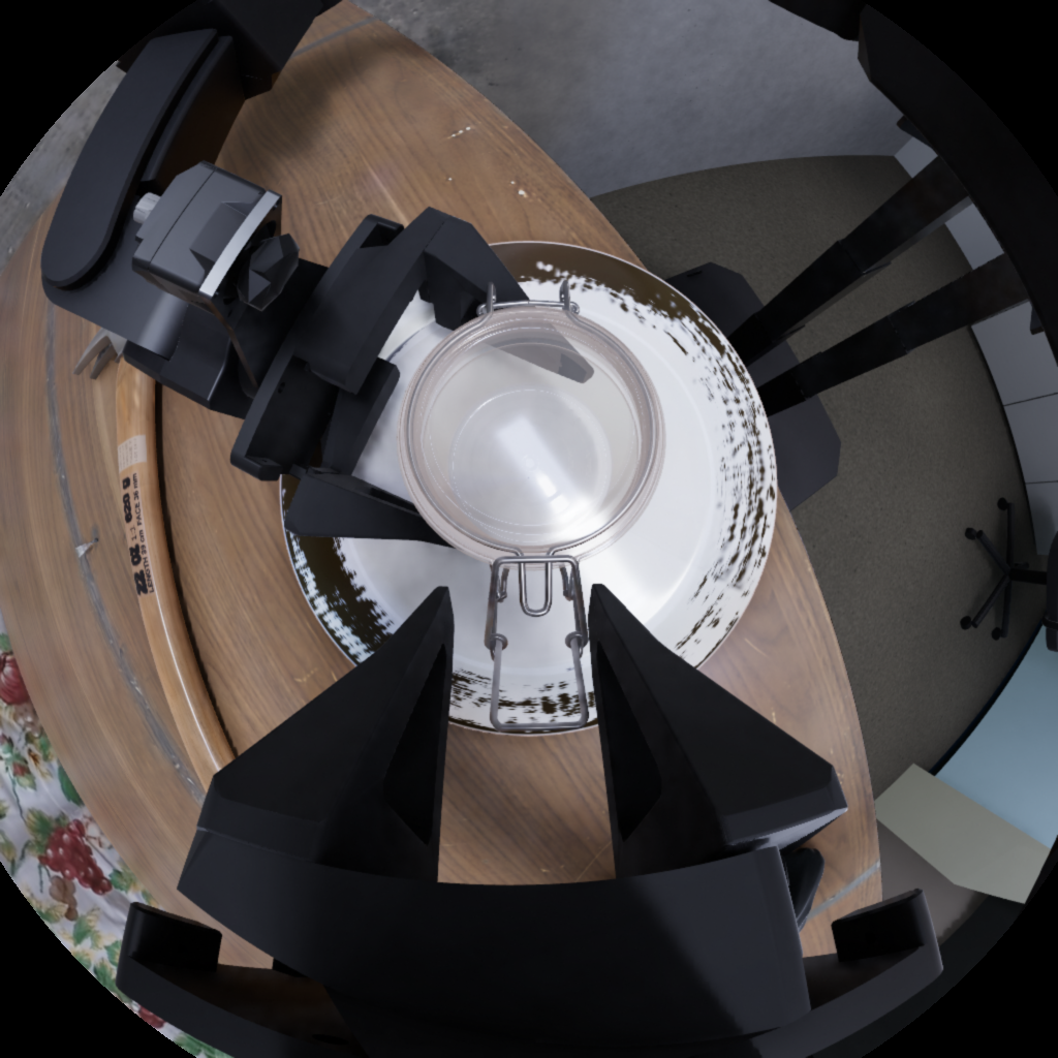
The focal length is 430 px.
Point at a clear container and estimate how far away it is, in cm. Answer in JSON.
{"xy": [566, 461], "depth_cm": 11.0}
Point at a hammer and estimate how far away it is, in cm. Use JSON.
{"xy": [149, 516], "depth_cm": 19.6}
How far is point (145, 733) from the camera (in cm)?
22.1
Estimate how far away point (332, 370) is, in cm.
12.0
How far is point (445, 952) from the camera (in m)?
0.027
